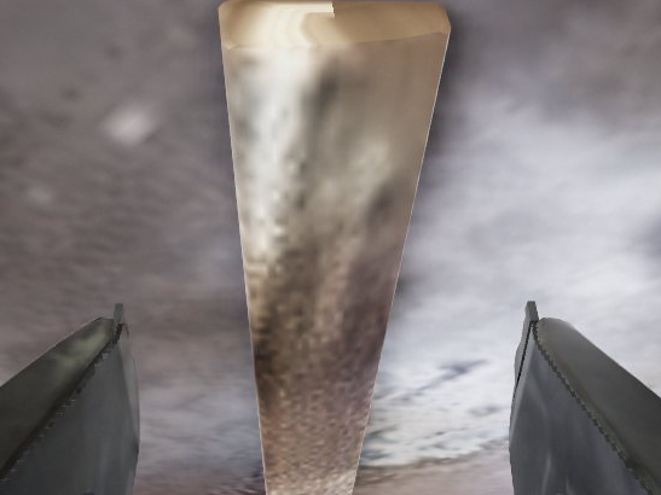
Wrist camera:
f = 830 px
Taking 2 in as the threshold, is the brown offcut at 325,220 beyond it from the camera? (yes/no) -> Yes
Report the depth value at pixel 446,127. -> 2.9 in
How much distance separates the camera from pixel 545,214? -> 3.3 in
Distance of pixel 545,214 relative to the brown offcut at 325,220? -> 0.9 in
